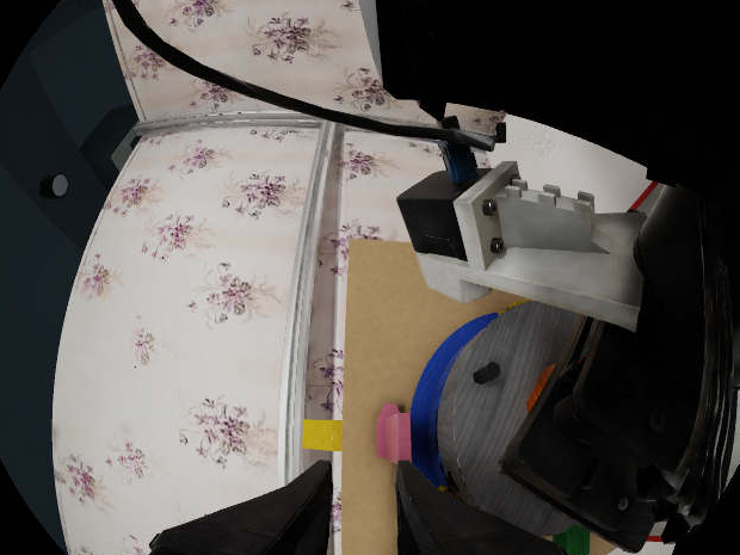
How much distance separates the camera from the spot at [377, 96]? Answer: 56.0 cm
What is the distance between the camera and the spot at [624, 189]? Answer: 23.4 cm
For this image, determine the depth of the spot at [629, 167]. Answer: 22.2 cm
